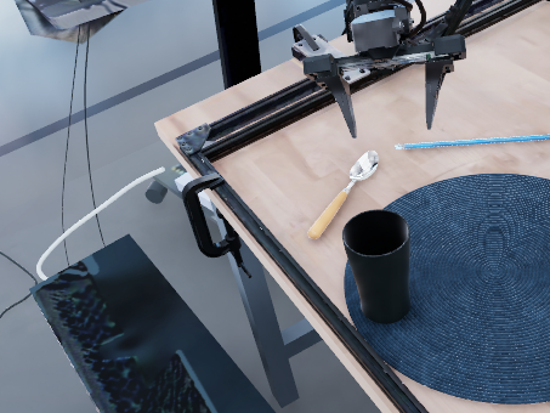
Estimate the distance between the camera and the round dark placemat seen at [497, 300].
94.1 cm, roughly.
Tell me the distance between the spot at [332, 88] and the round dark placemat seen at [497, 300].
Somewhere around 32.7 cm.
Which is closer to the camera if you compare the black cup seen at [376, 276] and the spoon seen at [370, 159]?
The black cup is nearer.
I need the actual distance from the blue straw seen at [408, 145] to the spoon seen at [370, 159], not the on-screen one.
They're about 6.5 cm apart.
